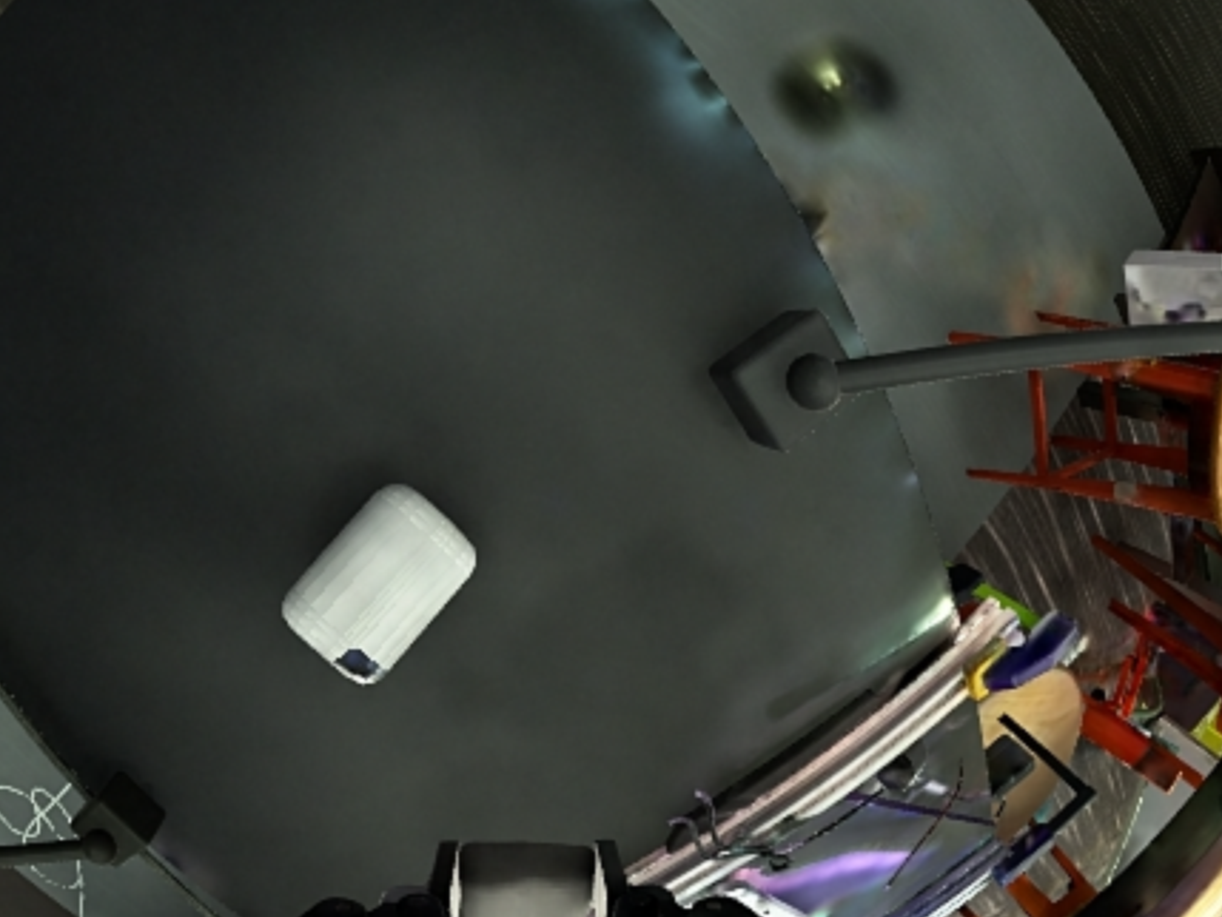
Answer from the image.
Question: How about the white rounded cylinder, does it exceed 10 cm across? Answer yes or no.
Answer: No.

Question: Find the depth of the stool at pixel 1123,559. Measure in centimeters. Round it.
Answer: 108 cm.

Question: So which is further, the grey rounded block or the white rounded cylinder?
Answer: The white rounded cylinder.

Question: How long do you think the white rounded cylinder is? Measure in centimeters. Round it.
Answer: 8 cm.

